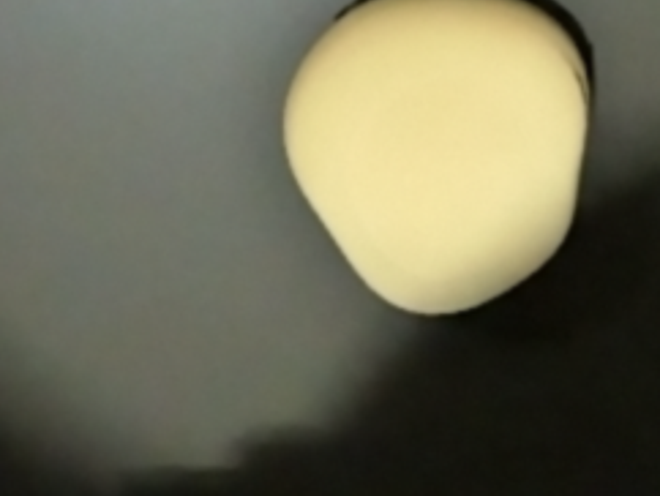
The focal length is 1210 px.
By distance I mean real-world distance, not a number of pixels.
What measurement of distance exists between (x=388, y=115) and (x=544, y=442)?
39 mm

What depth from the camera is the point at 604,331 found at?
4.03 inches

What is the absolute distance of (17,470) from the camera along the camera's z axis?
11.4 cm

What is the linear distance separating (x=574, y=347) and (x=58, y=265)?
44 millimetres

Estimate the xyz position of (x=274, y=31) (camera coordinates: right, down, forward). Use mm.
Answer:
(-4, -16, 91)

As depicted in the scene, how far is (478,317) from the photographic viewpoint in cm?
10.3

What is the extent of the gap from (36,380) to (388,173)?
1.59 inches

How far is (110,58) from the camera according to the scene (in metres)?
0.09

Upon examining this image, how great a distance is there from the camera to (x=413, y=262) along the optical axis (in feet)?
0.30

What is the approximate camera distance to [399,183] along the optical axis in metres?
0.09

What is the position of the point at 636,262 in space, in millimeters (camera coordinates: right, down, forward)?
(25, 1, 99)

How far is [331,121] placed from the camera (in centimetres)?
8.7

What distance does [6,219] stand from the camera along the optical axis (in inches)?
3.96
